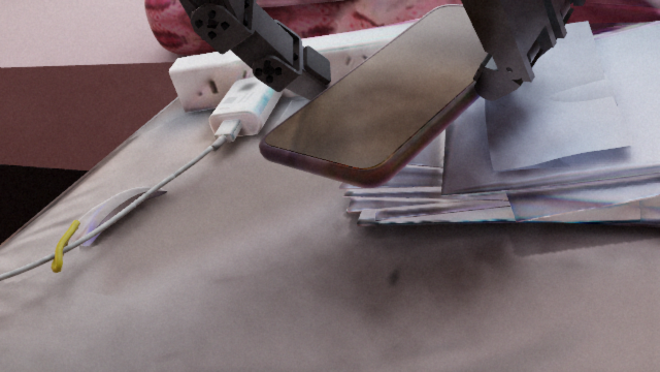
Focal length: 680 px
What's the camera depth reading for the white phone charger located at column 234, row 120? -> ~50.8 cm
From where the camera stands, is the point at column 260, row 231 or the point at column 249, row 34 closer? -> the point at column 249, row 34
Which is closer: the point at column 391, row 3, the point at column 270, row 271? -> the point at column 270, row 271
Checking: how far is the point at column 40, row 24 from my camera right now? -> ~107.1 cm
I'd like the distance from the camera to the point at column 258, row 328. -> ~33.9 cm
